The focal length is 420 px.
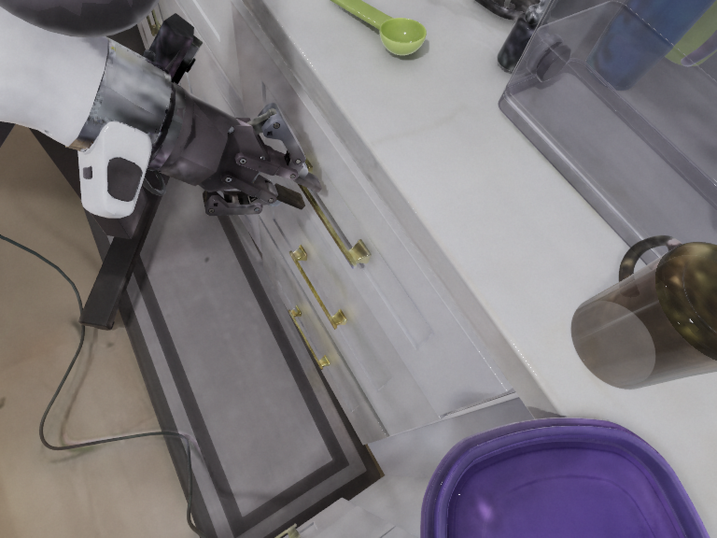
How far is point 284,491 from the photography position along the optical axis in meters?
1.04

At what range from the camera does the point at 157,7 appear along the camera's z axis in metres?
0.87

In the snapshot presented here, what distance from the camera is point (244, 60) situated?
54.3 cm

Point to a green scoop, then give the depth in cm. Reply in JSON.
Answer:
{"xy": [394, 29], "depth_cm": 39.8}

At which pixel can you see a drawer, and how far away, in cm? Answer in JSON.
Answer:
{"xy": [298, 299], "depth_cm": 91.7}

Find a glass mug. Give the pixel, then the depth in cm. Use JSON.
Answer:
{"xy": [652, 337], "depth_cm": 23.5}

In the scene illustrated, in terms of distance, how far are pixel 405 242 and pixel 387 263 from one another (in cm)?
5.2

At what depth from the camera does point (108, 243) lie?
48.73 inches

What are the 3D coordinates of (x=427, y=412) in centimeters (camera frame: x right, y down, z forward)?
(8.7, 18.1, 53.4)

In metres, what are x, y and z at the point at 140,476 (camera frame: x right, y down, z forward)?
(-0.523, 0.498, 1.014)

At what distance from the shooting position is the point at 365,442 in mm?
951

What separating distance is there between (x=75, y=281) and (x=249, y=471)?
71.6 cm

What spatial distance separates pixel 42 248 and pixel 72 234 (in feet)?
0.27

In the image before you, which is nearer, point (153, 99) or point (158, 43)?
point (153, 99)

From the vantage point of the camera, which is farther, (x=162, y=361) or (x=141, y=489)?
(x=162, y=361)

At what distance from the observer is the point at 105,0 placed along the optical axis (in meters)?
0.21

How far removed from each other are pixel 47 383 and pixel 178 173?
1.01 metres

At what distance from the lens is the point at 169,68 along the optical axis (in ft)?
1.26

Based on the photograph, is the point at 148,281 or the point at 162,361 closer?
the point at 162,361

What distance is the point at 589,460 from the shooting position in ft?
0.86
